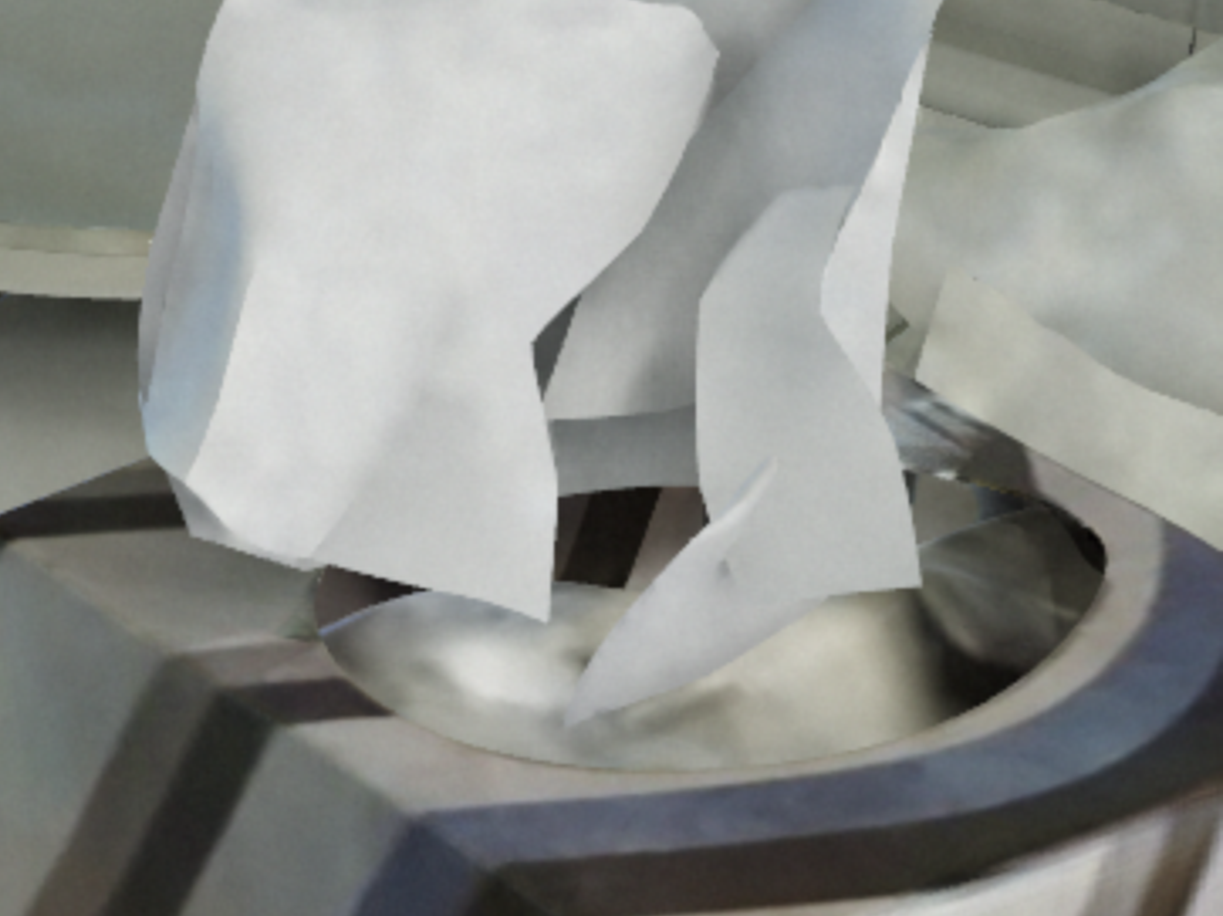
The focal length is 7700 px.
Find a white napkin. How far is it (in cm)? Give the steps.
Pixel: (582, 224)
Edges: (148, 250), (887, 301)
Size in pixels = √((887 − 148)² + (301 − 250)²) = 741 px
Physical size ≈ 7.8 cm
Depth = focal length × physical size / size in pixels = 7700 × 7.8 / 741 = 81.1 cm
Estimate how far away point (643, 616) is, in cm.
77.9
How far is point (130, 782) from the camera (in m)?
0.80
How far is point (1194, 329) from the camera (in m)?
1.12
